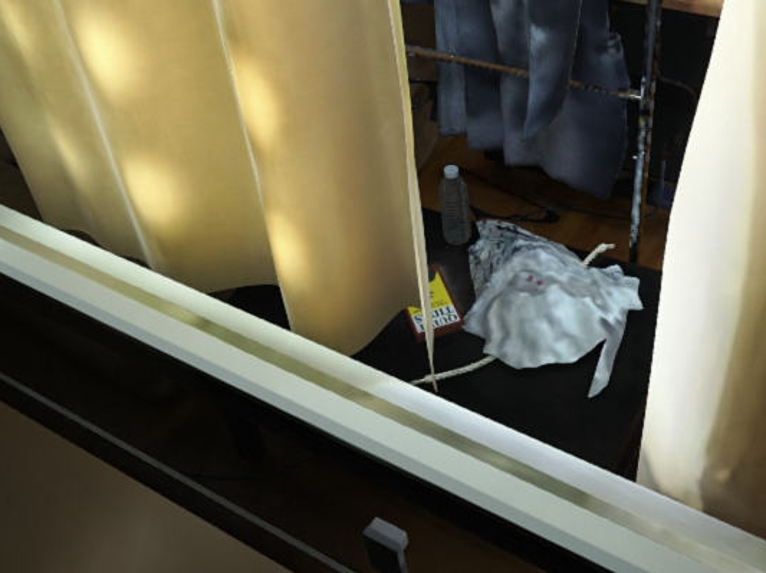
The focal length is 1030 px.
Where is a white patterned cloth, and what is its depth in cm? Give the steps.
Location: (525, 309)
Opposite edges: (473, 279), (621, 338)
Size in pixels = sqrt((621 - 473)^2 + (338 - 279)^2) = 159 px
Real size ≈ 33.5 cm
Distance = focal length * real size / size in pixels = 1030 * 33.5 / 159 = 217.0 cm
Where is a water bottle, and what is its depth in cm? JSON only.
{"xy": [457, 233], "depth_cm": 223.9}
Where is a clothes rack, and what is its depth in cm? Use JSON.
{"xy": [634, 256], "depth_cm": 215.0}
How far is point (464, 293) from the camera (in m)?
2.172
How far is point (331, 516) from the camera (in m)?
2.383
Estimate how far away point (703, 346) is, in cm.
118.6
